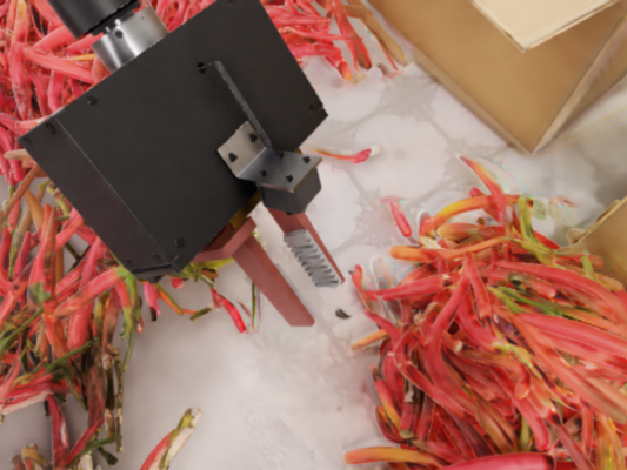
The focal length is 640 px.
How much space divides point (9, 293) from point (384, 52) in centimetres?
34.9

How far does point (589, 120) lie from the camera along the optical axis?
1.732 feet

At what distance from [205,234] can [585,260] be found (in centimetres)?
24.1

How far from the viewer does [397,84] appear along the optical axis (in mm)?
538

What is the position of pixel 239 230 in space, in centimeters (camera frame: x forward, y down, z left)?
(32.1, -0.2, 3.7)

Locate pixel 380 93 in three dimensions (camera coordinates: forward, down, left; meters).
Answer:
(0.534, -0.119, -0.056)

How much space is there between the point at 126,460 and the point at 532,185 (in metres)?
0.358

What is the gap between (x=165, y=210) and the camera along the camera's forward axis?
28.9cm

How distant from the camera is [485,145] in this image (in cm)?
51.6

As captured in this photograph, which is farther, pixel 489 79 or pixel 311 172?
pixel 489 79

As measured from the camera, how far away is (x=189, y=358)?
1.442 ft

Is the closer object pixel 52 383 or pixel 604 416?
pixel 604 416

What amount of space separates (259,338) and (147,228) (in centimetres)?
18.4

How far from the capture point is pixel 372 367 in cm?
43.6

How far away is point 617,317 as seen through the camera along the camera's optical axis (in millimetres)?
376

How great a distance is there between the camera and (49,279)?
16.97 inches

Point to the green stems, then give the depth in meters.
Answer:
(165, 457), 0.406 meters
